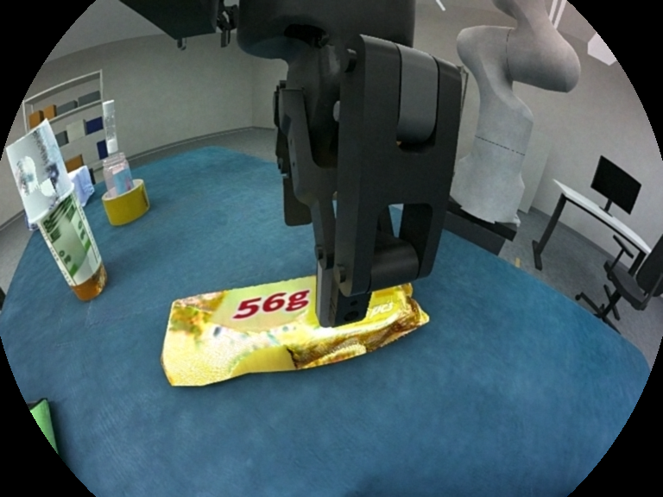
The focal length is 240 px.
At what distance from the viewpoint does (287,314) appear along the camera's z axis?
0.141 m

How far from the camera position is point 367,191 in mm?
43

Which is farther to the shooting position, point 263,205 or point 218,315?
point 263,205

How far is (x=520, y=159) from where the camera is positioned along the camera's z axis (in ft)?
1.005

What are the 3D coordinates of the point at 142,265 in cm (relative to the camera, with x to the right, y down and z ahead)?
(-24.0, 2.1, 23.4)

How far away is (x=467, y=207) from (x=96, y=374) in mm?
574

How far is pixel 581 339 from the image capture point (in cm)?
16.7

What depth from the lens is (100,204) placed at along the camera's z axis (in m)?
0.373

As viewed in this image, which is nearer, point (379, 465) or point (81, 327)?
point (379, 465)

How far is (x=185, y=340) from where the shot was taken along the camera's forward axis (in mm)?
117

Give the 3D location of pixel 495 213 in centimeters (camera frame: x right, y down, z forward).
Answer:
(30.4, -6.5, 36.1)

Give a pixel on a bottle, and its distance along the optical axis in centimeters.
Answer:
(67, 241), 13.3 centimeters

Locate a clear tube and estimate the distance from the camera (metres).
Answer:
[107,116], 0.208 metres

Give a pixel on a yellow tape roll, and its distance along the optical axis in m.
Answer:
(116, 214), 0.289 m

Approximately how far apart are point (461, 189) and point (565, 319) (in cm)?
30.3

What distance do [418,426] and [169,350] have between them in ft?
0.570

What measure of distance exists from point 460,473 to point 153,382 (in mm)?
238

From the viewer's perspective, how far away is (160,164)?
60.7 cm

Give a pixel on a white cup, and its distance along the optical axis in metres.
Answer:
[71,189], 0.130 metres

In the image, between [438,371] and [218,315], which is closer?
[218,315]

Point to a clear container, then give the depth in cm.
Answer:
[121,174], 27.9 cm

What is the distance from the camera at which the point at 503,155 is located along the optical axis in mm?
311
